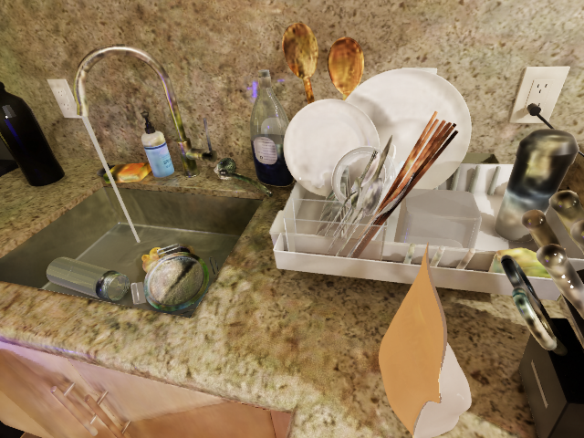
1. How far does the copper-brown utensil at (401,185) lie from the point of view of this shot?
about 42.5 cm
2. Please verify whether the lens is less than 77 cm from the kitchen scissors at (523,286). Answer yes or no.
yes
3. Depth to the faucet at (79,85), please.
about 71.8 cm
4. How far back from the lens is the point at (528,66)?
about 65.0 cm
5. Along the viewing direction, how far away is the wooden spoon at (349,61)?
about 66.0 cm
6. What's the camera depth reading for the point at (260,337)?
about 49.9 cm
